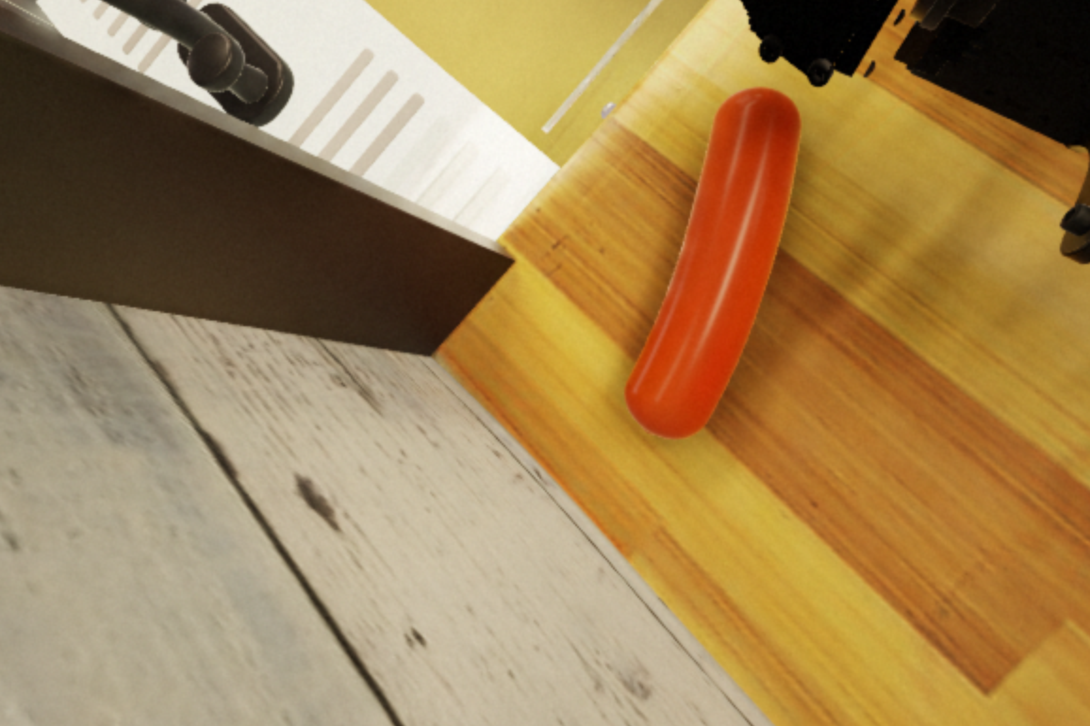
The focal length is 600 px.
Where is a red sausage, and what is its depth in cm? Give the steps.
Pixel: (685, 336)
Endpoints: (662, 437), (776, 90)
Apparent size = √((776 - 662)² + (437 - 90)²) = 365 px
Real size ≈ 10.7 cm
Distance = focal length × real size / apparent size = 600 × 10.7 / 365 = 17.6 cm
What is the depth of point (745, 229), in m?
0.172
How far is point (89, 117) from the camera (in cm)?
9.3
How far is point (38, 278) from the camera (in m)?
0.105
